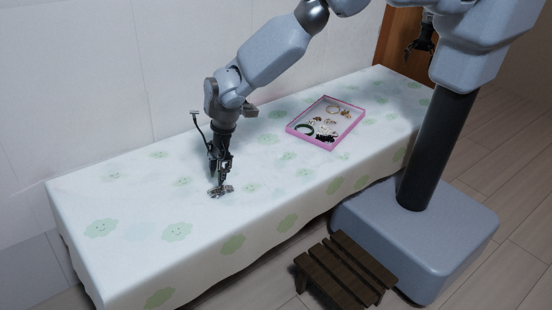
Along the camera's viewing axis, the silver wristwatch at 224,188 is 1.15 m out.
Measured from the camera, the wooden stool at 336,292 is 1.30 m away.
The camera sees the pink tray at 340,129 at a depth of 1.47 m.
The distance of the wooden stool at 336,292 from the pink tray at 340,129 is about 0.60 m.
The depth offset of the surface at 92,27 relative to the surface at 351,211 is -0.49 m.
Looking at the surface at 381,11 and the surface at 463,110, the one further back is the surface at 381,11.
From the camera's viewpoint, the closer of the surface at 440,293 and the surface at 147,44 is the surface at 147,44.
